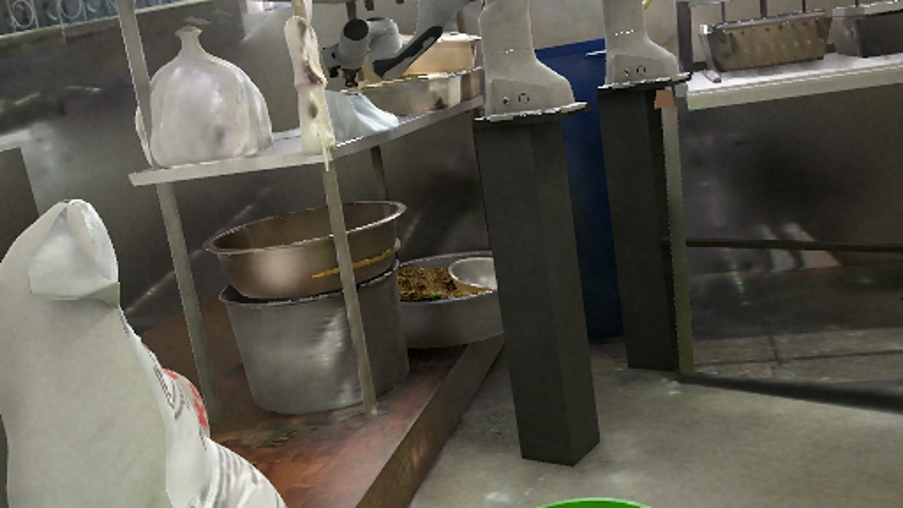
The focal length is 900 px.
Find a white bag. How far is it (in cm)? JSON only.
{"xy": [208, 92], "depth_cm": 207.5}
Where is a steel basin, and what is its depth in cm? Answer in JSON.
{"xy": [307, 235], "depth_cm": 259.7}
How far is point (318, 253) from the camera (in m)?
2.150
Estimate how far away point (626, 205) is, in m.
2.509
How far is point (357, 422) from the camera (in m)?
2.165
